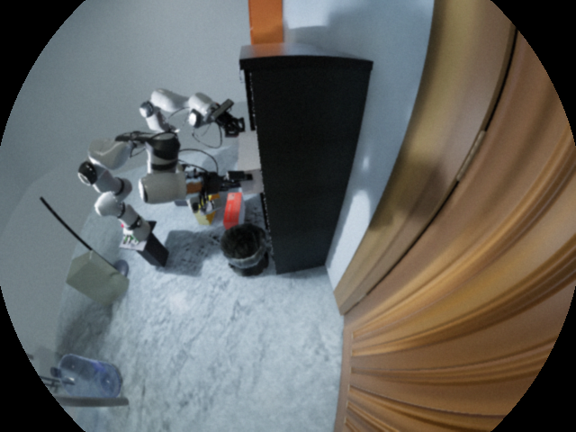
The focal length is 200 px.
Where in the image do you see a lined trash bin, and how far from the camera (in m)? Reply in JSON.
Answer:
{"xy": [245, 236], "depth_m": 1.303}

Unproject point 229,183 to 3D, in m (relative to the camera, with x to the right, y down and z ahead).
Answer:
(-0.188, -0.105, 0.627)

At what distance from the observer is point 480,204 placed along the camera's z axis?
0.226 m

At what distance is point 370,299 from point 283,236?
0.477 m

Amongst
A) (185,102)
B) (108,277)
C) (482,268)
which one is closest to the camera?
(482,268)

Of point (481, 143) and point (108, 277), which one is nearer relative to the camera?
point (481, 143)

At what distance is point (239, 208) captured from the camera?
1.427m

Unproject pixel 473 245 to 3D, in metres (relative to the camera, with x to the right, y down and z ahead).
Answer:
(0.306, 0.048, 0.235)

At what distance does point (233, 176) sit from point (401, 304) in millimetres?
605

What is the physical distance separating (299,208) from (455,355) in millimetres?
713

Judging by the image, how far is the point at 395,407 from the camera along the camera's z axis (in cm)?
30.9

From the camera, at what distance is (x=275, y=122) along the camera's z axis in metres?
0.521

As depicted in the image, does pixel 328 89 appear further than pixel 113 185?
No

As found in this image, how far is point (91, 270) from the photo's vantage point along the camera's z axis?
2.766ft

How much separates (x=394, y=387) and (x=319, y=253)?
2.788 ft

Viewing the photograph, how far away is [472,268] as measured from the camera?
231 millimetres

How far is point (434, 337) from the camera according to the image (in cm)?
28.7

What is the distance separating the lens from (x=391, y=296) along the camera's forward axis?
530mm

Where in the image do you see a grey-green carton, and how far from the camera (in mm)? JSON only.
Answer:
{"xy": [103, 283], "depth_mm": 955}
